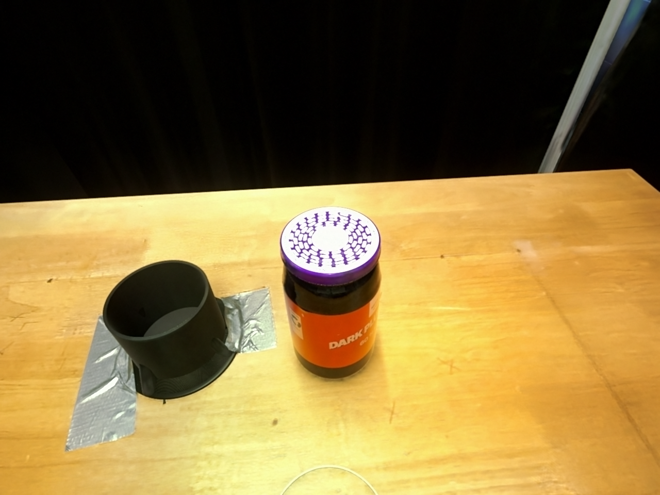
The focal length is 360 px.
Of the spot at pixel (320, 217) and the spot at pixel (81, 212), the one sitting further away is the spot at pixel (81, 212).
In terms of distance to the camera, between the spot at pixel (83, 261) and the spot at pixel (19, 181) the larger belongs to the spot at pixel (19, 181).
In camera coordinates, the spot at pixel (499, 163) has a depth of 31.1 inches.
